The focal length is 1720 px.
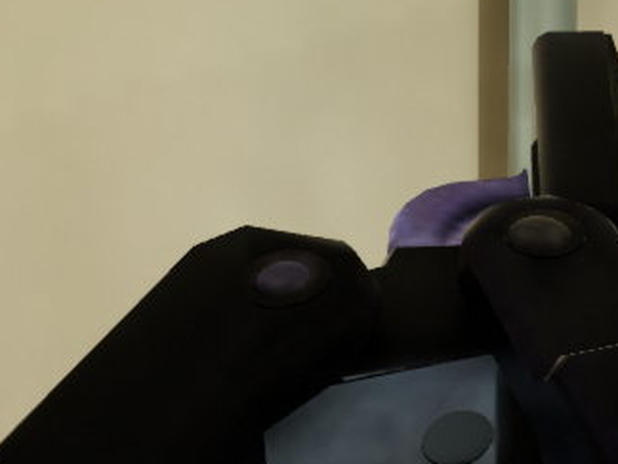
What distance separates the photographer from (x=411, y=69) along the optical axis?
33.1 centimetres

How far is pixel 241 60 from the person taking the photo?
0.333m

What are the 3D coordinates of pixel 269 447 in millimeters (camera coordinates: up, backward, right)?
(-15, -120, -3)

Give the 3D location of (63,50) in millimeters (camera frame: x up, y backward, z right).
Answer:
(35, -335, -46)

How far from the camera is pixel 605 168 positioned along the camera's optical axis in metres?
0.136

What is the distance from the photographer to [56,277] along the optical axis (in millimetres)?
346

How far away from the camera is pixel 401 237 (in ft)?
0.445

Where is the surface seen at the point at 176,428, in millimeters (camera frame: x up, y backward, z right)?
(-12, -107, -8)

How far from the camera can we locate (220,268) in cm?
12.2

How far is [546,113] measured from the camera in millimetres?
147

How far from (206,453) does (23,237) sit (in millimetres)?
243

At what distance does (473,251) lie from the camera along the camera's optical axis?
123mm

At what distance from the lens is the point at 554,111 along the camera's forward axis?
0.146 metres
